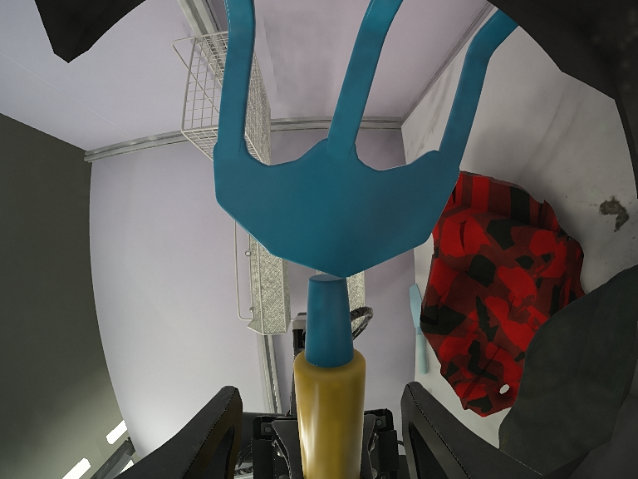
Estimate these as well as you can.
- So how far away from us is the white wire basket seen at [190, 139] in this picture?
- It's roughly 31.9 centimeters from the lens.
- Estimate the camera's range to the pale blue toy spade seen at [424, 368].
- It's about 55.6 centimeters away.
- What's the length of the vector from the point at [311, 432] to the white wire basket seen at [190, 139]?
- Around 34.5 centimeters.
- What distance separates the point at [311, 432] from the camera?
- I'd say 8.3 centimeters.
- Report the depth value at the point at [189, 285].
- The depth is 69.4 centimeters.
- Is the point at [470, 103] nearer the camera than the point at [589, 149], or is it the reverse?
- The point at [470, 103] is the nearer one.
